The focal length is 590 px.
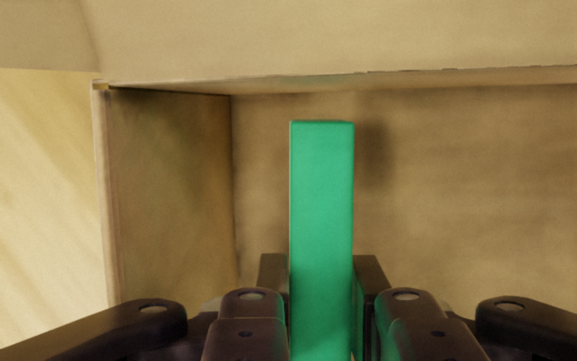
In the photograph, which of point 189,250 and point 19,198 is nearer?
point 189,250

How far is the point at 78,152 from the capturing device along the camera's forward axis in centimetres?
22.5

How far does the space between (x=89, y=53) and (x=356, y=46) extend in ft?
0.20

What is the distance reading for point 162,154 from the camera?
0.16 meters

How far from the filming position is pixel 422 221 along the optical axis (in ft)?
0.59

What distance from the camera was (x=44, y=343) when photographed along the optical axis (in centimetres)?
9.3

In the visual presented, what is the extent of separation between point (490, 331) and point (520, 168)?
0.08 m

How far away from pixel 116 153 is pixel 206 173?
48 mm

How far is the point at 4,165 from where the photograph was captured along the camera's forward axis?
0.781 ft

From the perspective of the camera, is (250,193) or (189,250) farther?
(250,193)

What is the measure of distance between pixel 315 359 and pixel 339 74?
69 mm

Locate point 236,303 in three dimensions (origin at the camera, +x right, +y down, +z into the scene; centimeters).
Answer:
(-1.0, 2.3, 10.9)

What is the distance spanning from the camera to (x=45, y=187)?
233 mm

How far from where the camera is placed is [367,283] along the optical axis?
131 millimetres

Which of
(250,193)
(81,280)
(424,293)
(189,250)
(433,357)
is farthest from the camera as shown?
(81,280)

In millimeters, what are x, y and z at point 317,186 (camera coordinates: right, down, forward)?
(7, 1, 137)

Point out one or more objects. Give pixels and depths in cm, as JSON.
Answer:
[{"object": "green block", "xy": [317, 241], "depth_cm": 13.8}]

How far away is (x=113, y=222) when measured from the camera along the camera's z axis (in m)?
0.14
